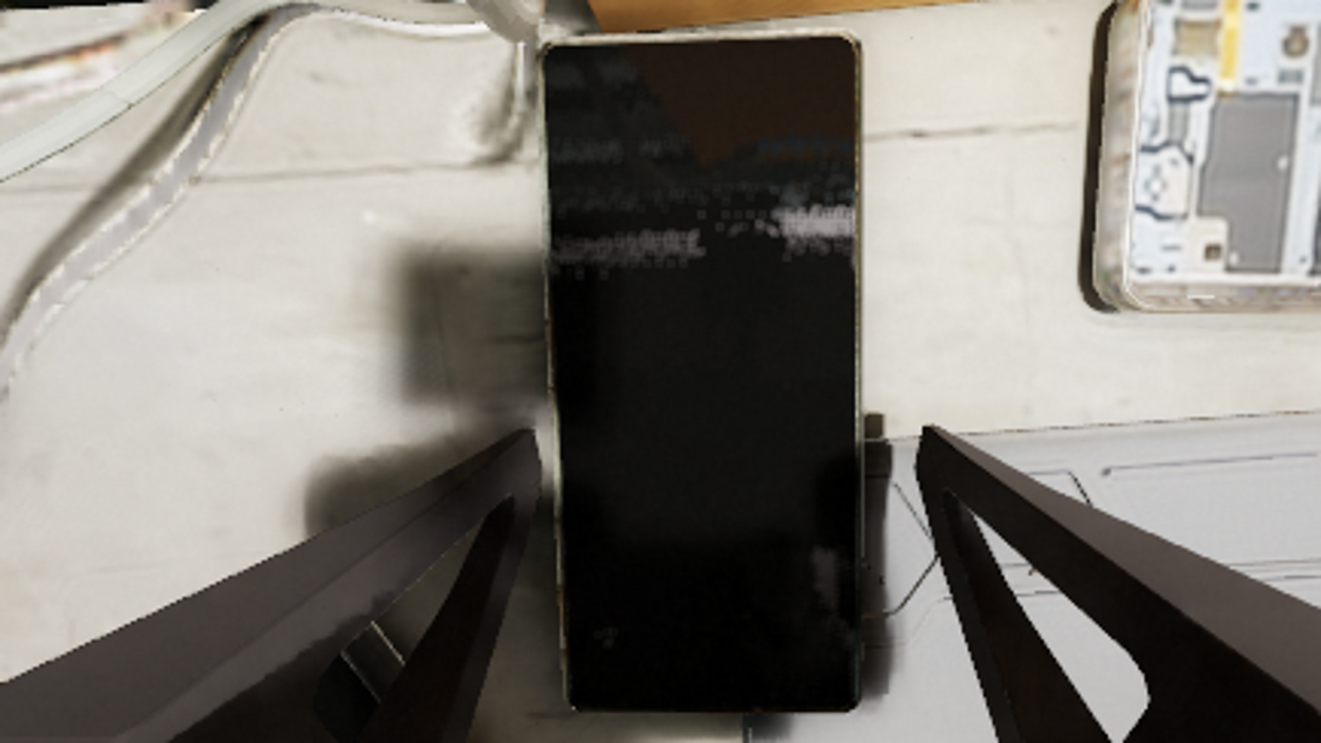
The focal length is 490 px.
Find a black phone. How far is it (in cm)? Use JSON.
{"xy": [756, 153], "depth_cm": 11.4}
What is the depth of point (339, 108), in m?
0.127
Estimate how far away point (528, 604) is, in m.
0.138
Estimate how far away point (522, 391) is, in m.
0.133
